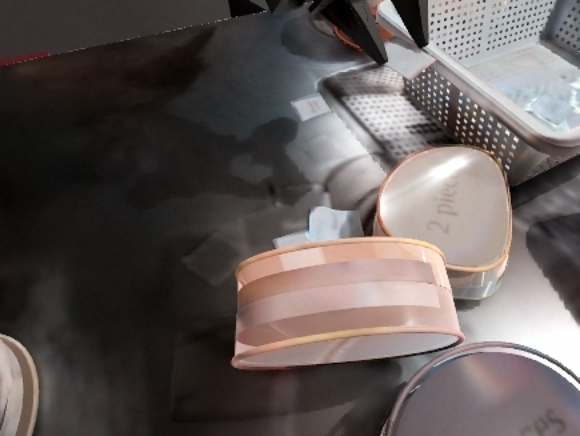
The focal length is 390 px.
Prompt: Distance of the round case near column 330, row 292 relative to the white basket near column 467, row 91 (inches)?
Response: 10.8 inches

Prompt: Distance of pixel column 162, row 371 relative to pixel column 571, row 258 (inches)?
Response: 16.3 inches

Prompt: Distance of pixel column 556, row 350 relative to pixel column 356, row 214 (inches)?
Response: 9.1 inches

